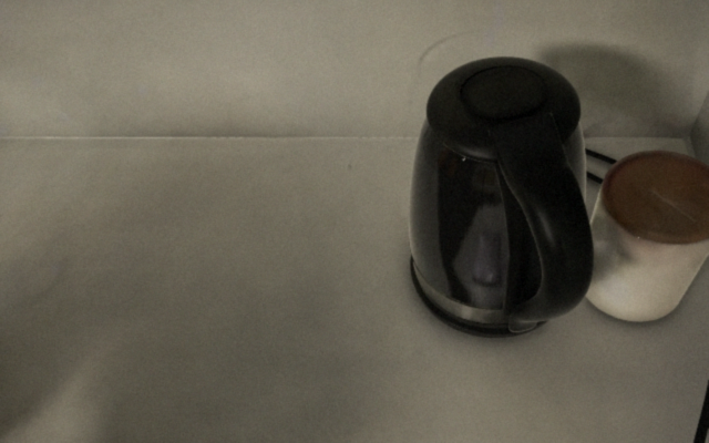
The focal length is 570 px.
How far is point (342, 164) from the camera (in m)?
0.727
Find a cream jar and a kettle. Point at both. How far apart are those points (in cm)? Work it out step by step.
Cream jar: pixel (623, 256), depth ≈ 47.7 cm
Kettle: pixel (495, 249), depth ≈ 45.0 cm
Difference in the image plane ≈ 11.4 cm
Depth difference = 47.7 - 45.0 = 2.7 cm
Total distance = sqrt(difference in the image plane^2 + depth difference^2) = sqrt(11.4^2 + 2.7^2) = 11.7 cm
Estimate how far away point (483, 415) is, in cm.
50.8
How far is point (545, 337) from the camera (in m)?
0.545
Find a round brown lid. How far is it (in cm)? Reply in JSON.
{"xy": [643, 183], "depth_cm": 47.0}
